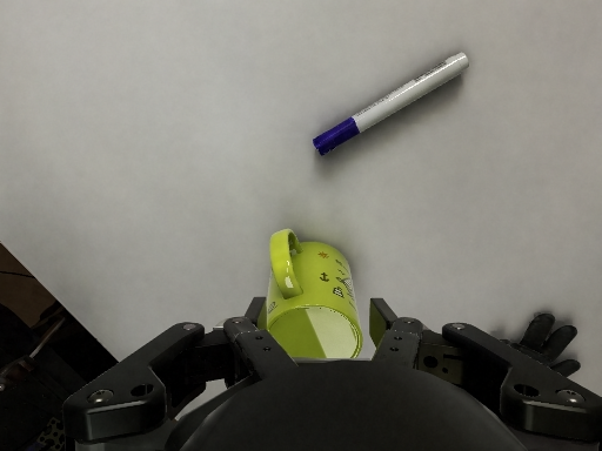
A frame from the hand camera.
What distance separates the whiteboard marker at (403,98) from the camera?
About 0.265 meters.
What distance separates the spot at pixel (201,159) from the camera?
About 0.306 meters.
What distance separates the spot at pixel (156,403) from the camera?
About 0.089 meters.
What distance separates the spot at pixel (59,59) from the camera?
About 0.269 meters.
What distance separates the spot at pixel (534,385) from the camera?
About 0.094 meters.
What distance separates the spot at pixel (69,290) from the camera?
About 0.379 meters.
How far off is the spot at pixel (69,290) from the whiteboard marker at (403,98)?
Looks like 0.397 meters.
